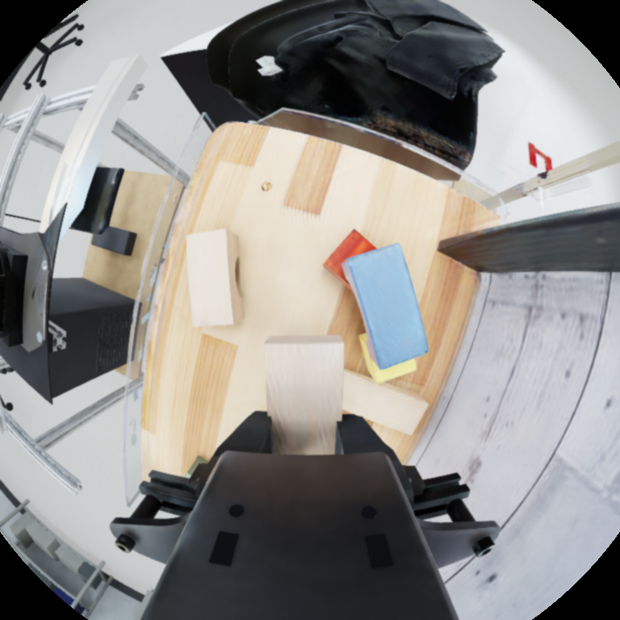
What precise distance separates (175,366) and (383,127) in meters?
0.399

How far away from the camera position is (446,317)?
18.8 centimetres

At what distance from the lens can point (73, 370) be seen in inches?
13.57

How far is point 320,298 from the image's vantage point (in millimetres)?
187

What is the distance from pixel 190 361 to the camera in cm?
19.3

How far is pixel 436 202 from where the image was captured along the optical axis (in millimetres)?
179

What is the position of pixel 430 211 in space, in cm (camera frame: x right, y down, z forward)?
(9.4, -7.7, 18.0)

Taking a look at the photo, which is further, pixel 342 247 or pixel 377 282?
pixel 342 247

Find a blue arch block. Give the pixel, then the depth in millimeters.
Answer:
[380, 304], 128 millimeters

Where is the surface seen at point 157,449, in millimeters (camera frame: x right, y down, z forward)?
(-150, 137, 203)

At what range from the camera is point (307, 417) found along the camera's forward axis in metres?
0.094

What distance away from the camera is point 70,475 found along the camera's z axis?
216 mm

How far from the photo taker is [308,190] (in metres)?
0.179

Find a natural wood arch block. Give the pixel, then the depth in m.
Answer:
[209, 261], 0.156 m

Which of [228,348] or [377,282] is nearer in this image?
[377,282]

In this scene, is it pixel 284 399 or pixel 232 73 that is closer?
pixel 284 399

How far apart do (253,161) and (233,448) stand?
190mm

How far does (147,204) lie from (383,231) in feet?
2.021

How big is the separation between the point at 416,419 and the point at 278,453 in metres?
0.124
